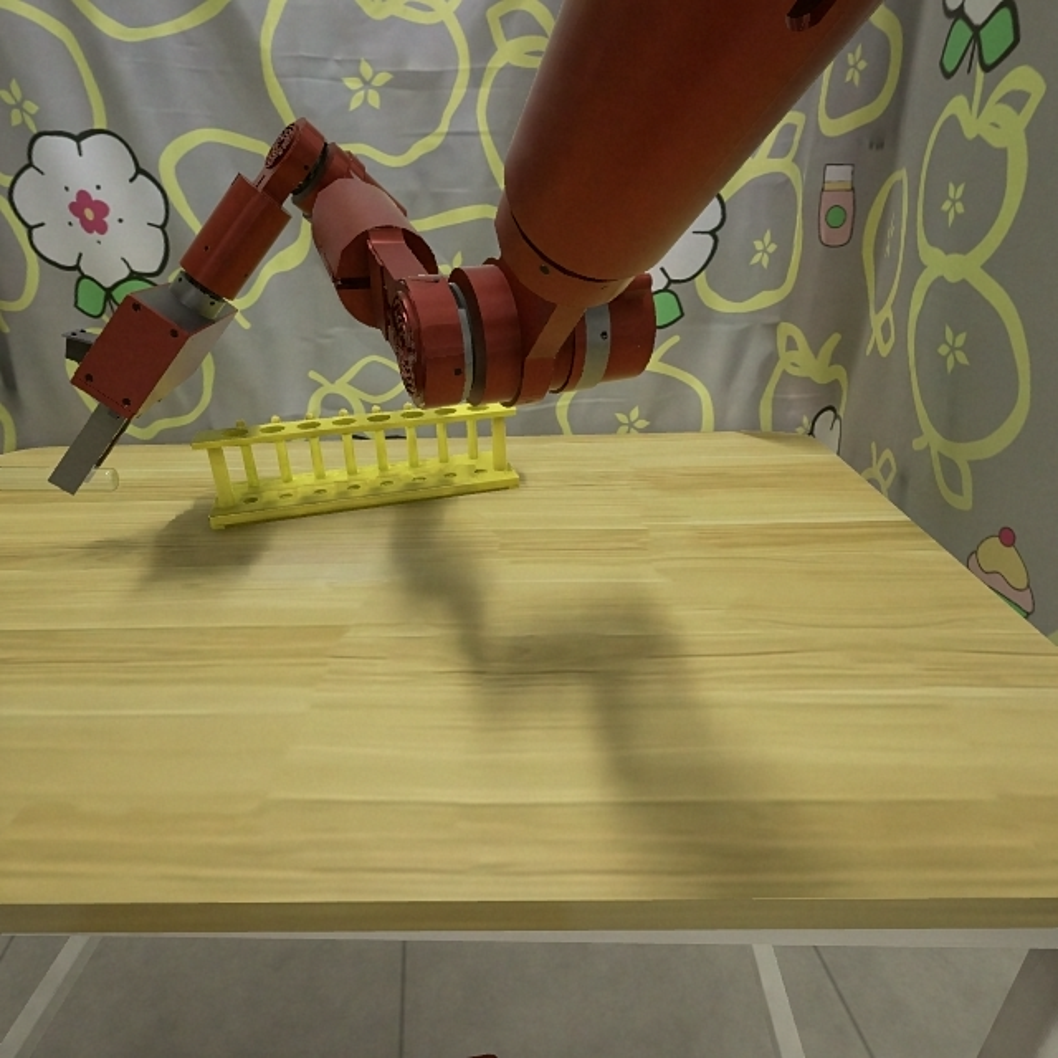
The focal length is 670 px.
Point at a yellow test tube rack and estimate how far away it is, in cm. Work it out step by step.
Pixel: (405, 488)
Opposite edges: (213, 476), (505, 436)
Size in the image = √((505 − 213)² + (476 − 436)²) = 295 px
Physical size ≈ 27.2 cm
Depth = focal length × physical size / size in the image = 670 × 27.2 / 295 = 61.8 cm
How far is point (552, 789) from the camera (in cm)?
33.1
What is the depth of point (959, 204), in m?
0.458
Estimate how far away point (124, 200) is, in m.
0.727
